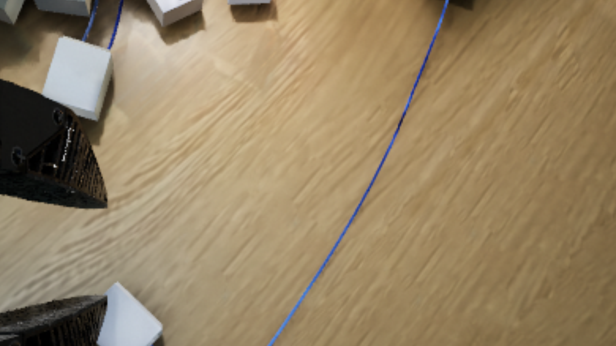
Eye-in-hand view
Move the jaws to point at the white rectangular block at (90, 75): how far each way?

20 millimetres left and 86 millimetres up

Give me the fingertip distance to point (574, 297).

294 millimetres

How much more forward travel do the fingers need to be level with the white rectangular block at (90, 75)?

27 millimetres

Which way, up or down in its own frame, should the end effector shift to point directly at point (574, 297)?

down

